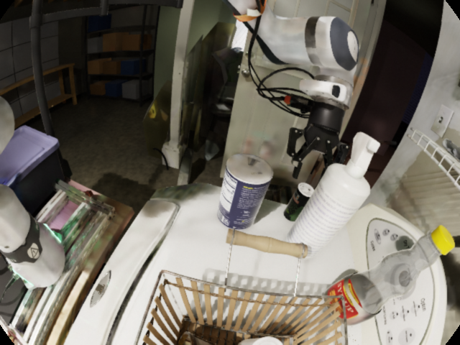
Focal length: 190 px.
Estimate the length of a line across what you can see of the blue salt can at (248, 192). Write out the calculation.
Real span ~ 8.2 cm
Edges: (221, 187), (264, 196)
Span in pixels = sqrt((264 - 221)**2 + (196 - 187)**2) = 44 px
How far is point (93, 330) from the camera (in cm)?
18.7
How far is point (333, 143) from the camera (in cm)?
35.6
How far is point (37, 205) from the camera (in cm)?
40.8
